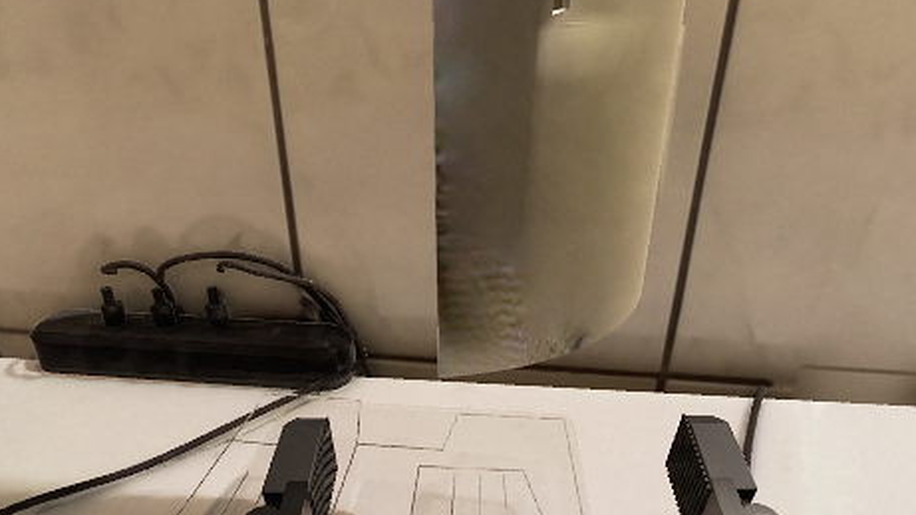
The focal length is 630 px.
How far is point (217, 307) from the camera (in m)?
0.54
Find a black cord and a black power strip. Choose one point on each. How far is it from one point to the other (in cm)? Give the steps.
Black cord: pixel (132, 472), depth: about 43.2 cm
Black power strip: pixel (227, 343), depth: about 51.8 cm
Offset in the image plane: about 9.0 cm
Depth offset = 51.8 - 43.2 = 8.6 cm
Straight-line distance = sqrt(offset in the image plane^2 + depth offset^2) = sqrt(9.0^2 + 8.6^2) = 12.4 cm
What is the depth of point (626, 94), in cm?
14.7
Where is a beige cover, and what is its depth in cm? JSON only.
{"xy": [513, 68], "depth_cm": 12.4}
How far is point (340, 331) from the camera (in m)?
0.54
